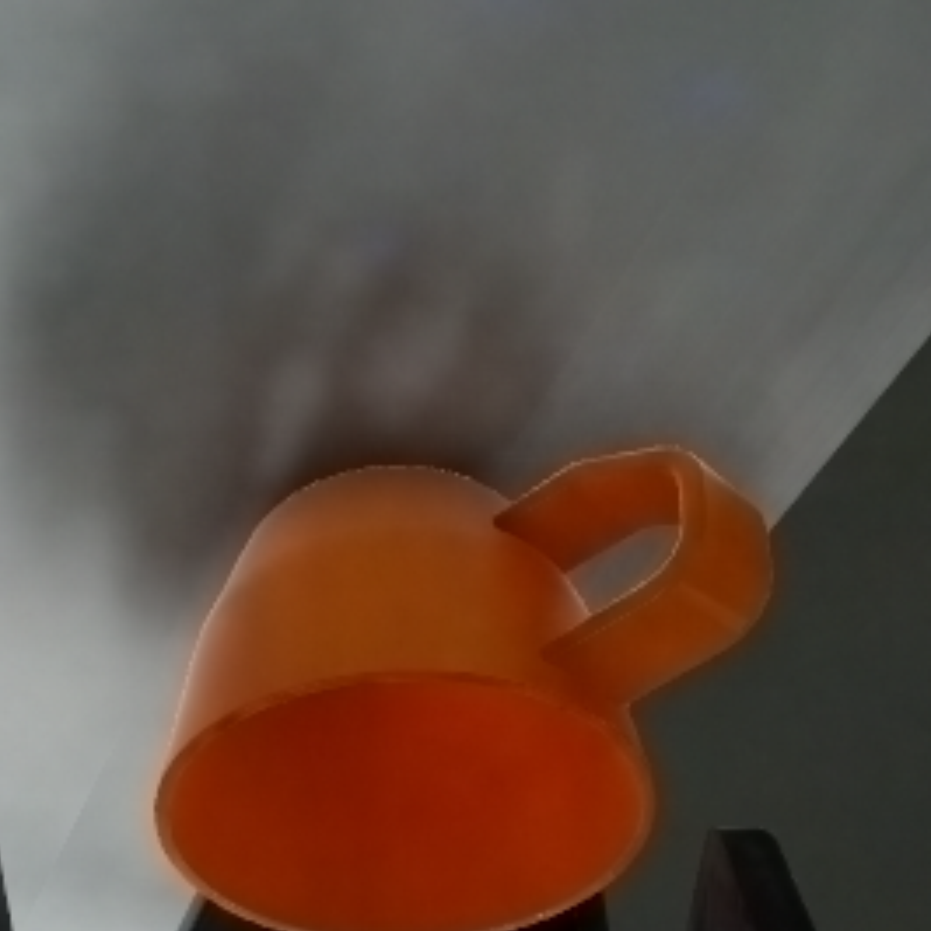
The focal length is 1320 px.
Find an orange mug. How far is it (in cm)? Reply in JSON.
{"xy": [348, 642], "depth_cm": 13.1}
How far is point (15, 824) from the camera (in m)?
0.221
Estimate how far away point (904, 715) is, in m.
1.407
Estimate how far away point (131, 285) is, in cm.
14.1
